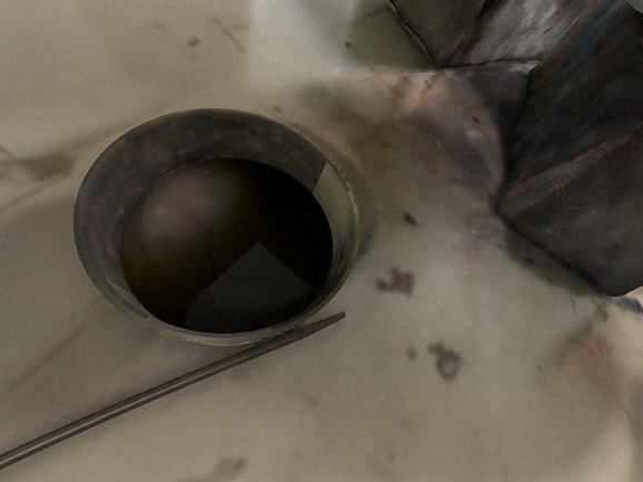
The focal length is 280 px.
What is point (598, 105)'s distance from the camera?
0.142 metres

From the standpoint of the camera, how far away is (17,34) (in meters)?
0.146

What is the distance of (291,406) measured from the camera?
0.357 ft

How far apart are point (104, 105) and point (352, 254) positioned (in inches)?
5.51

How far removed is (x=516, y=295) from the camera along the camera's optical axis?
0.524 ft

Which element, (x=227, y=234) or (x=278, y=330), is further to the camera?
(x=227, y=234)

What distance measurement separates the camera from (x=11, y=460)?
0.084 meters

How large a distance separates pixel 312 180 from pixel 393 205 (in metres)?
0.059

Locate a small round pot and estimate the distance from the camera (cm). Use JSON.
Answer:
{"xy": [249, 186], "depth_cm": 12.6}

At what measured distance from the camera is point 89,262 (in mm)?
77

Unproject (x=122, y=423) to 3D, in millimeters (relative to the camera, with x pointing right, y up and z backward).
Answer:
(-63, -59, -96)

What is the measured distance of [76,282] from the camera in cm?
10.9

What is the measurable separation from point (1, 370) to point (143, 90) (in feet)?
0.426

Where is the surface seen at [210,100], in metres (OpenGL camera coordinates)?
(-0.060, 0.077, -0.160)

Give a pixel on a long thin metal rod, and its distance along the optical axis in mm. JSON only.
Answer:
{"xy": [63, 432], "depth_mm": 88}

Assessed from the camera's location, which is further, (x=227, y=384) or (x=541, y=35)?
(x=541, y=35)

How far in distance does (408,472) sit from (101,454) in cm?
10.6

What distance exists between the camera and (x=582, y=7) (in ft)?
0.835

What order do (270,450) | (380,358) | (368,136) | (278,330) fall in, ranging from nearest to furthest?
(278,330) < (270,450) < (380,358) < (368,136)
